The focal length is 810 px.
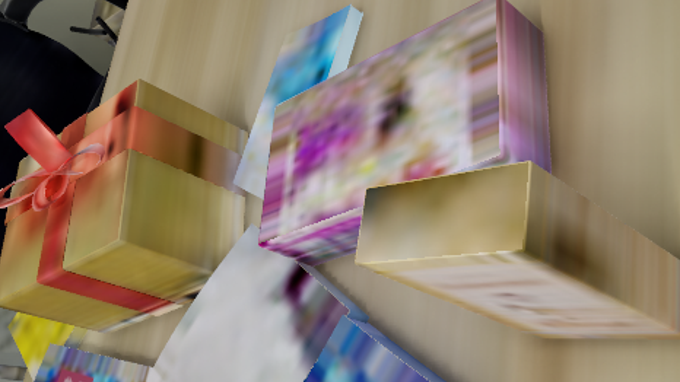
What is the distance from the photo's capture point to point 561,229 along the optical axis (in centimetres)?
32.0

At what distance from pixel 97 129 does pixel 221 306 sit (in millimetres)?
188

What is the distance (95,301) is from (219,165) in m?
0.159

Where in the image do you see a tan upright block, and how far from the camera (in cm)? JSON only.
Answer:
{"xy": [581, 257], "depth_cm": 32.9}

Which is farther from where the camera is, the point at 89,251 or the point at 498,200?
the point at 89,251

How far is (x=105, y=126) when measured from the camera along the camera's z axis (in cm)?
66.2

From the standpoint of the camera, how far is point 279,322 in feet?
1.901

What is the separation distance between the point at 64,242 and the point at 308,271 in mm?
204

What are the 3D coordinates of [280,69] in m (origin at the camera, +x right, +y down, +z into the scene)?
(-0.051, -0.106, 0.703)

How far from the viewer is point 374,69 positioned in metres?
0.551

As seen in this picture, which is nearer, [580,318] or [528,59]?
[580,318]

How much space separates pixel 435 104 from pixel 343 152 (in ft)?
0.255

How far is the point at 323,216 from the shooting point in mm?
537

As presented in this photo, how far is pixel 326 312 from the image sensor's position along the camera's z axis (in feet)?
1.817

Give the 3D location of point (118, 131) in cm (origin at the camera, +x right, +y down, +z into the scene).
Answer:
(-17.5, -4.7, 64.2)

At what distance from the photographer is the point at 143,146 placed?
0.633 metres

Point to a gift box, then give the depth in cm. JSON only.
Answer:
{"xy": [137, 181], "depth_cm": 62.0}

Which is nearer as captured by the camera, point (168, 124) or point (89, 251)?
point (89, 251)

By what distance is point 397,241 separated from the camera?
345 mm
